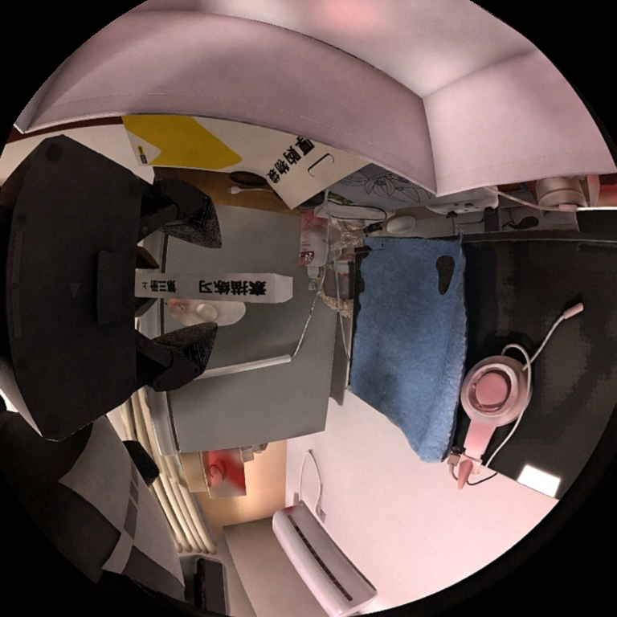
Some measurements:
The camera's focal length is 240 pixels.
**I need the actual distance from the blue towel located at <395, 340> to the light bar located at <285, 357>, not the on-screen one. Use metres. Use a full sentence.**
Measured in 3D, the distance from the blue towel located at <395, 340> to the light bar located at <285, 357> is 0.303 m.

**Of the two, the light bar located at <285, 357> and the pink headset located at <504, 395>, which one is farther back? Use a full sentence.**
Ranking the light bar located at <285, 357> and the pink headset located at <504, 395> by depth, the farther comes out as the light bar.

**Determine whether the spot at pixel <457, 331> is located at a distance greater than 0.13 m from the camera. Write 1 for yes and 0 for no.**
1

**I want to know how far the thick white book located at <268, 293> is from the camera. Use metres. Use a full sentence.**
From where the picture was taken, the thick white book located at <268, 293> is about 0.180 m away.

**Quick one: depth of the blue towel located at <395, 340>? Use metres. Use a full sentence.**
In camera coordinates, the blue towel located at <395, 340> has a depth of 0.403 m.

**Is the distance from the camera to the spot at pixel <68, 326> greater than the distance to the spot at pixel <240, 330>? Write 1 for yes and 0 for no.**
0

